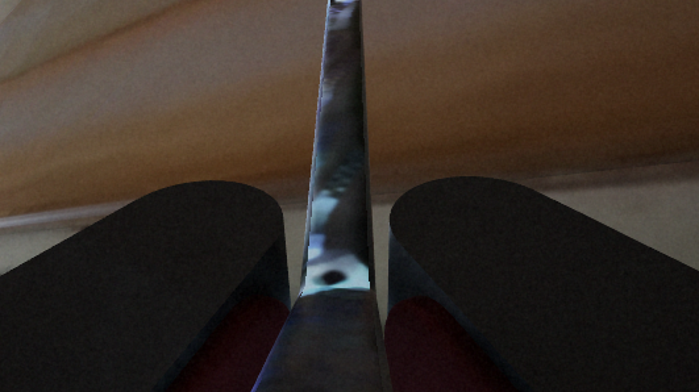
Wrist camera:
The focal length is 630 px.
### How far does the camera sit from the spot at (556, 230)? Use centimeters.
The spot at (556, 230) appears at a camera distance of 6.6cm.

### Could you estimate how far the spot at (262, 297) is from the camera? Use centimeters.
From where the picture was taken, the spot at (262, 297) is about 6.2cm away.

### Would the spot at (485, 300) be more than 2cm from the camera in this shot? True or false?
True.

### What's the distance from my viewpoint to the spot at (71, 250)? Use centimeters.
The camera sees the spot at (71, 250) at a depth of 6.4cm.

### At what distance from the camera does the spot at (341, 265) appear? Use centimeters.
The spot at (341, 265) is at a depth of 7.6cm.

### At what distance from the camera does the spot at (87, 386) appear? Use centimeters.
The depth of the spot at (87, 386) is 4.9cm.

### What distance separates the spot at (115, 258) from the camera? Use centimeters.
The spot at (115, 258) has a depth from the camera of 6.3cm.

